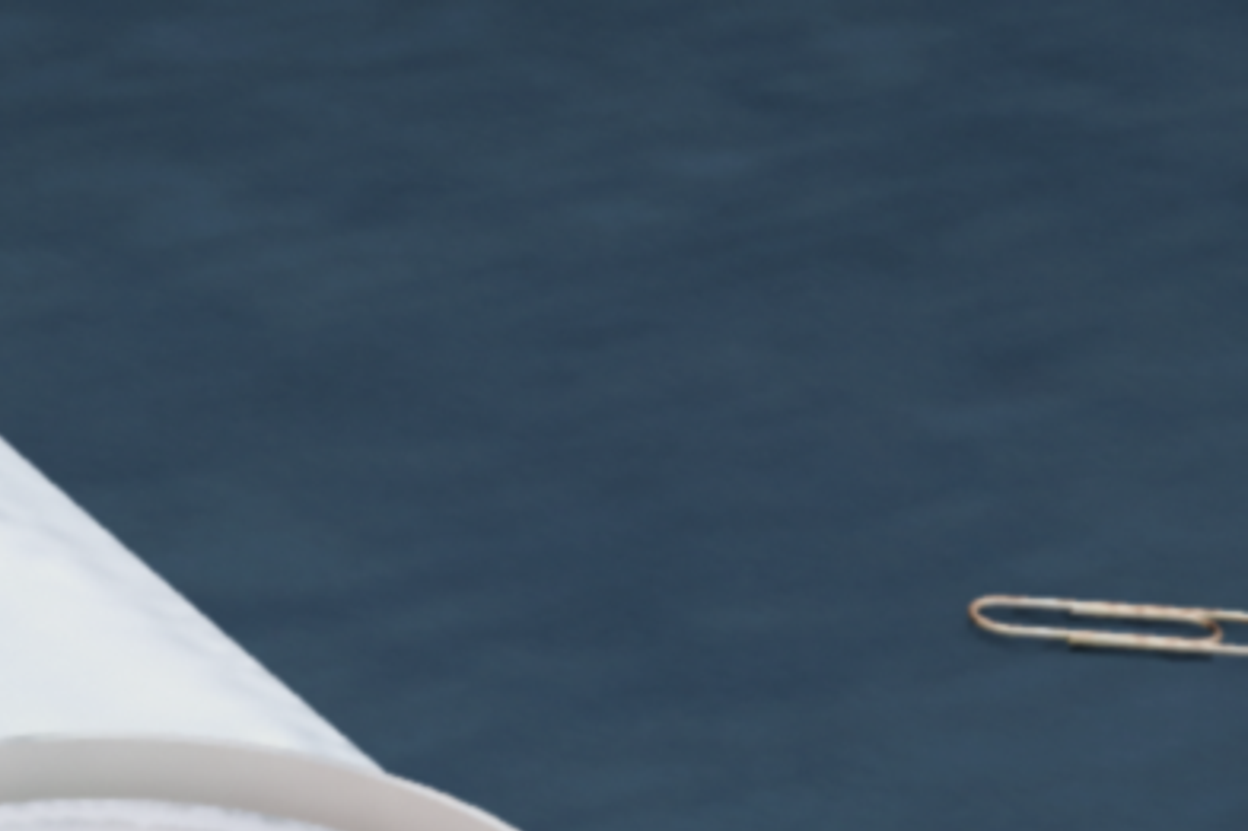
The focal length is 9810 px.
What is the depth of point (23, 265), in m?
0.905
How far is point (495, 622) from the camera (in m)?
0.843
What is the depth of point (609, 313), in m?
0.909
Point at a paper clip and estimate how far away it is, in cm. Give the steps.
Pixel: (1154, 616)
Endpoints: (968, 614), (1222, 632)
Size in pixels = √((1222 - 968)² + (632 - 614)²) = 255 px
Actual size ≈ 2.3 cm
Depth = focal length · actual size / size in pixels = 9810 · 2.3 / 255 = 88.5 cm
